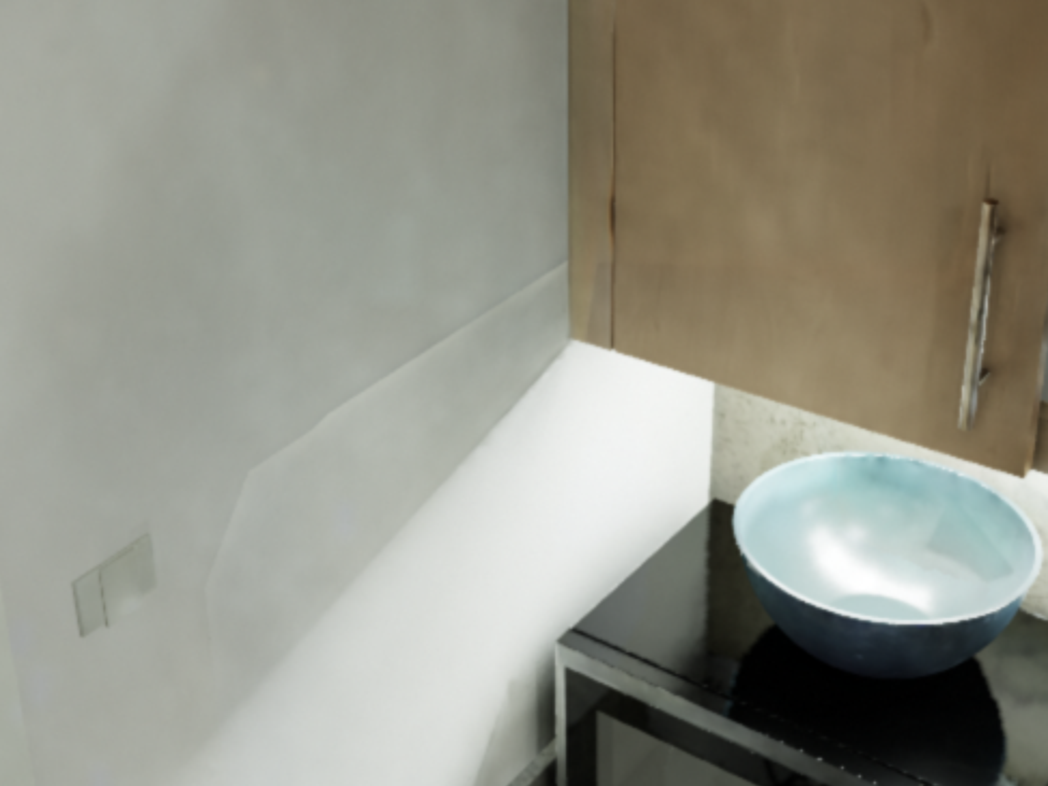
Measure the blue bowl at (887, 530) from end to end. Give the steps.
Actual size ≈ 28.7 cm
Endpoints: (744, 565), (1041, 565)
Size in the image = 1041 − 744 = 297 px
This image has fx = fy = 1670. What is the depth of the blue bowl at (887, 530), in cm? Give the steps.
Distance = focal length × actual size / size in the image = 1670 × 28.7 / 297 = 161.4 cm
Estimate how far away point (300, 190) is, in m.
1.25
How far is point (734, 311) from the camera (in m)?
1.50
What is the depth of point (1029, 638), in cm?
167.8
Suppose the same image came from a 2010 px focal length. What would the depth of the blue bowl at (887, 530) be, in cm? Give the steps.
Distance = focal length × actual size / size in the image = 2010 × 28.7 / 297 = 194.2 cm
